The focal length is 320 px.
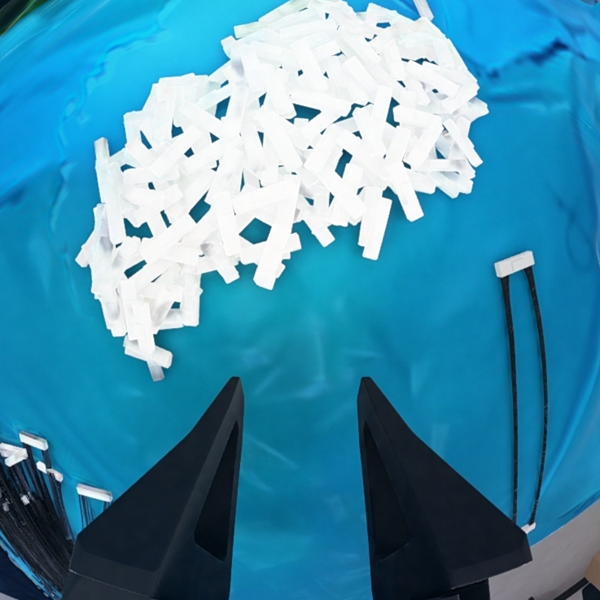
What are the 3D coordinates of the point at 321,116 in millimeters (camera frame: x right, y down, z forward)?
(11, -88, 137)

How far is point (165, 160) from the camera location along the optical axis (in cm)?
13.3

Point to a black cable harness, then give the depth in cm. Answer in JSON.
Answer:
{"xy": [540, 327], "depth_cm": 17.4}

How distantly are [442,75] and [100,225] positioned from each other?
20.5cm

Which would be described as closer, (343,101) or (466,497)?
(466,497)

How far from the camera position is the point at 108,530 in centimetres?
4.2

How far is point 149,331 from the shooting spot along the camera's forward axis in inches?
5.81

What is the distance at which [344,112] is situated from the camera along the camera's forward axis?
0.443ft

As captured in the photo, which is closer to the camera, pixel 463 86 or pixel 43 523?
pixel 463 86

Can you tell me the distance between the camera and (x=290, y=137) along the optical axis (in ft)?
0.458

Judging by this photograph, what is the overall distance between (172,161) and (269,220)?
0.182ft

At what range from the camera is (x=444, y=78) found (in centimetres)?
13.1

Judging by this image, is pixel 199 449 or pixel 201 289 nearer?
pixel 199 449

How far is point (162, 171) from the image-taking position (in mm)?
134

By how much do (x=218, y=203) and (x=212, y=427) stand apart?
9.6 centimetres

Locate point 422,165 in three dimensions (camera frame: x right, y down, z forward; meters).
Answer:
(0.064, -0.070, 0.151)

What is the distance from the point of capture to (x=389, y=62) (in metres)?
0.133
